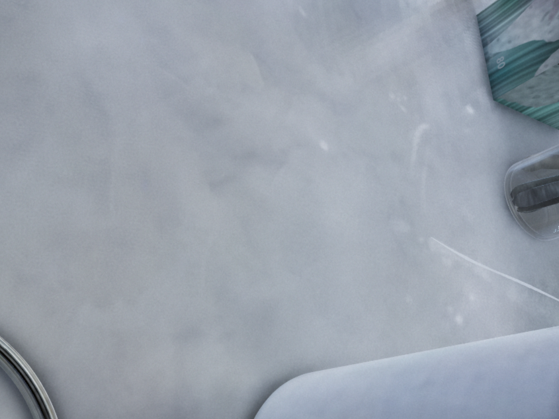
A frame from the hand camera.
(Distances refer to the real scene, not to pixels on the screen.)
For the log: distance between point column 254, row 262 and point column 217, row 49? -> About 6.0 inches.
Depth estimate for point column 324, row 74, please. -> About 17.6 inches.
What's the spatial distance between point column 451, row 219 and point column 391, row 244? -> About 3.2 inches.
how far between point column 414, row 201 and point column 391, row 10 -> About 7.6 inches.
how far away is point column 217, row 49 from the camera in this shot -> About 15.4 inches.
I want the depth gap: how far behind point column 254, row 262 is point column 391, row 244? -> About 3.0 inches.
